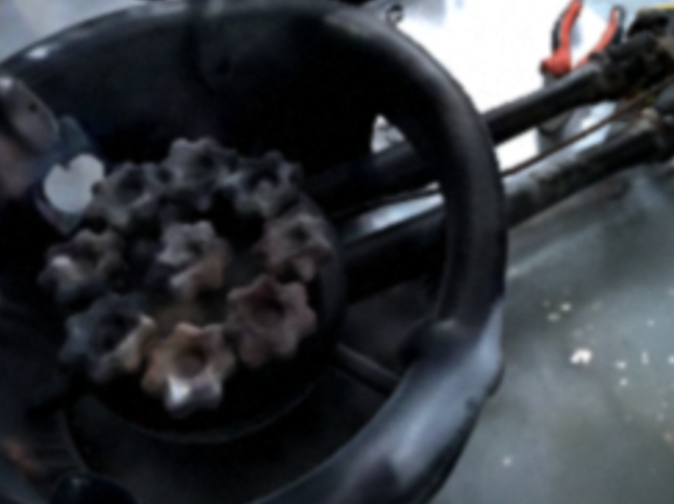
Q: Is the surface at (101, 333) more remote from the camera than the black gas burner located at (184, 217)? True or false?
A: false
Q: Range to the surface at (198, 311)? Use a full sentence.
A: The distance between the lens and the surface at (198, 311) is 374 millimetres.
Q: How far is the surface at (189, 364) from where the picture was taken? Use a full sentence.
A: Seen from the camera, the surface at (189, 364) lies at a depth of 337 millimetres.
